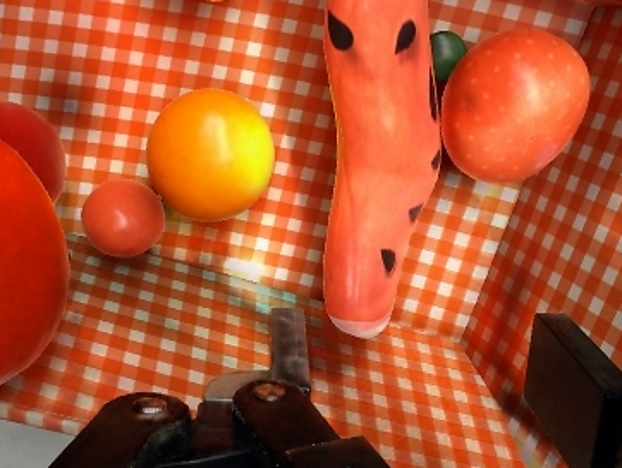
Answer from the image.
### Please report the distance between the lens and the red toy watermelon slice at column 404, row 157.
9.1 inches.

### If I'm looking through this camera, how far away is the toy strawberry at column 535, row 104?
9.0 inches.

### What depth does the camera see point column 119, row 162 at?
11.2 inches.

